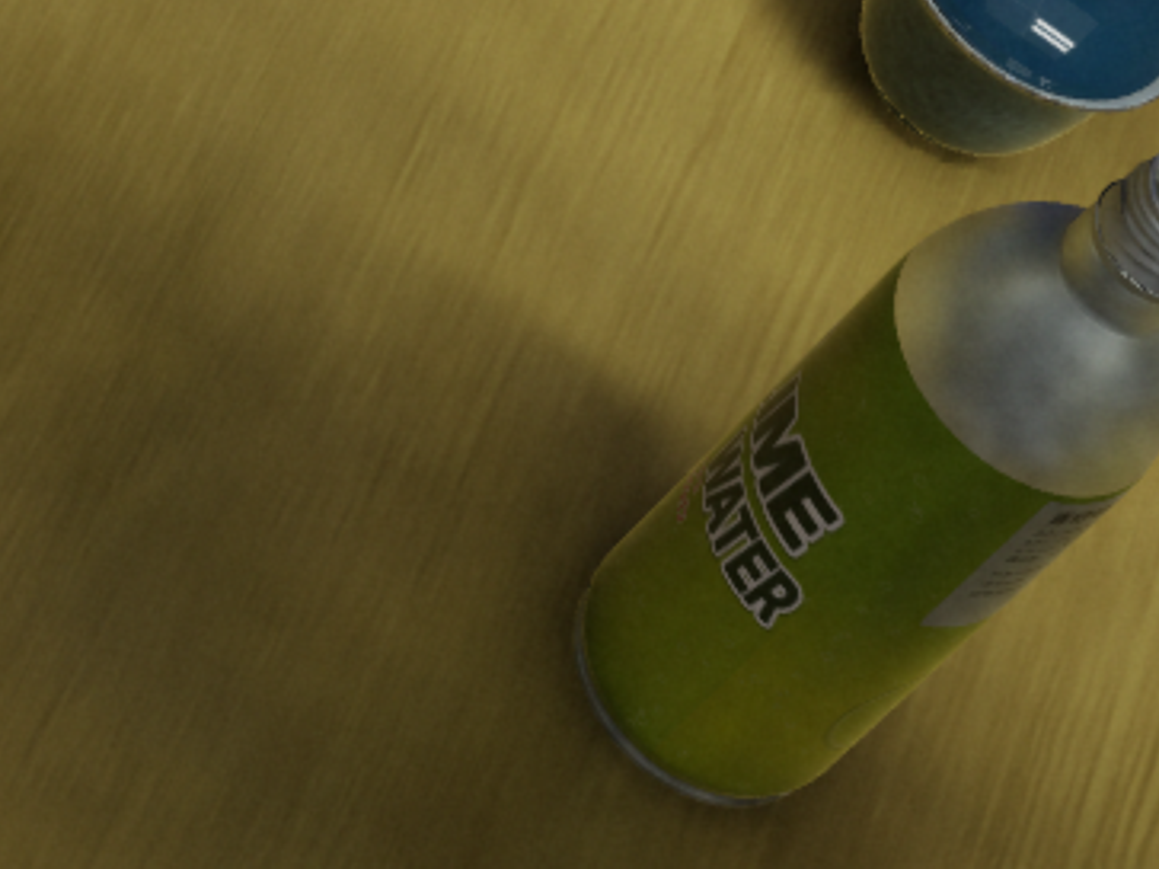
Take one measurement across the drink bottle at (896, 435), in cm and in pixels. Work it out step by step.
Physical size ~ 6.5 cm
Edge pixels: (811, 350), (1037, 576)
Apparent size = sqrt((1037 - 811)**2 + (576 - 350)**2) = 320 px
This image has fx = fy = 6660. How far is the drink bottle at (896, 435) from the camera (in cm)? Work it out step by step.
Distance = focal length * physical size / apparent size = 6660 * 6.5 / 320 = 135.3 cm
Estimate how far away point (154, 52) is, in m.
1.455
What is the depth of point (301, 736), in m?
1.374
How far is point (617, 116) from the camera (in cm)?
152.1
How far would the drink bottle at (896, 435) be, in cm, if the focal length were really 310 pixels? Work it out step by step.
Distance = focal length * physical size / apparent size = 310 * 6.5 / 320 = 6.3 cm
